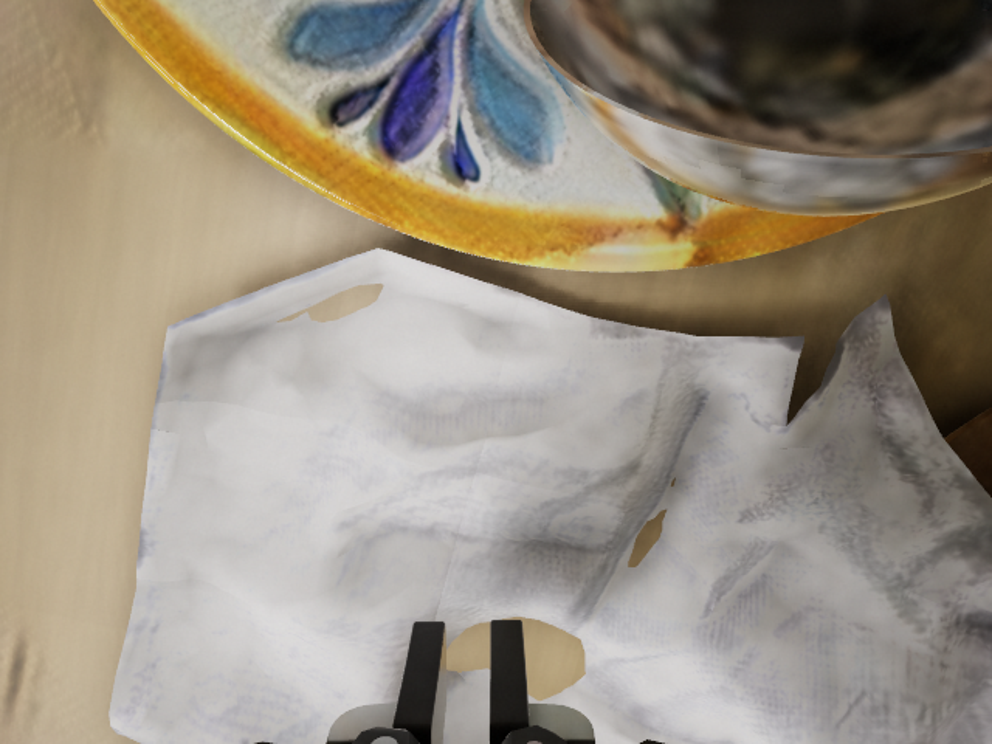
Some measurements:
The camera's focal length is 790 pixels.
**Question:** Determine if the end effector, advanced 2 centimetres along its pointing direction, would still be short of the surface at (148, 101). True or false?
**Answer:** True

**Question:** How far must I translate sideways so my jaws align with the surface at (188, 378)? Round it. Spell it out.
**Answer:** Left by seven centimetres

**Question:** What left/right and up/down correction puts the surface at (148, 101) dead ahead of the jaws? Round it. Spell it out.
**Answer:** Left by seven centimetres / up by twelve centimetres

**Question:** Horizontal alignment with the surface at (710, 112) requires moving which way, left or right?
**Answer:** Right

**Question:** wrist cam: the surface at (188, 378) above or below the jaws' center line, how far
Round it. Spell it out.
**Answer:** Up by six centimetres

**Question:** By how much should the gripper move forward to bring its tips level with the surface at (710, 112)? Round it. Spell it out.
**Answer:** One centimetre

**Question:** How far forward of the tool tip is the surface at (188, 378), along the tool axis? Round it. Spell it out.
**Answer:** Two centimetres

